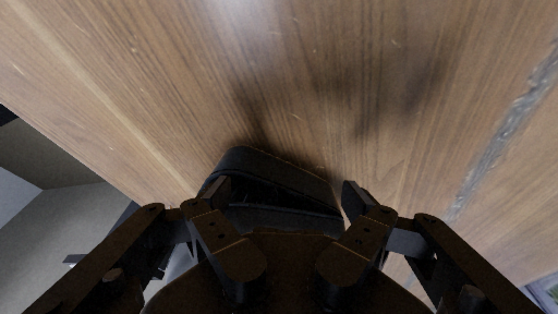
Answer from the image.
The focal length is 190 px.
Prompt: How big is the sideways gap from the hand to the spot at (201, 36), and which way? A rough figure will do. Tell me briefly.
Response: Approximately 6cm to the left.

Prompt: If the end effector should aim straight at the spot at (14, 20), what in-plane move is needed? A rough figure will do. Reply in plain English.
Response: 20cm to the left and 12cm up to line up with the spot at (14, 20).

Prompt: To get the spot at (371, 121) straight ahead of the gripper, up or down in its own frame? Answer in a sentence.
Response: For pointing at the spot at (371, 121), the required vertical shift in the end effector's frame is up.

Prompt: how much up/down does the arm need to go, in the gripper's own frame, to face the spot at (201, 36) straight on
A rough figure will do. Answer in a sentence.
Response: Move 11cm up.

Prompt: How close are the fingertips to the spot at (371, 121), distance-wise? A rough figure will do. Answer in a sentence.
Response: The fingertips are 10cm from the spot at (371, 121).

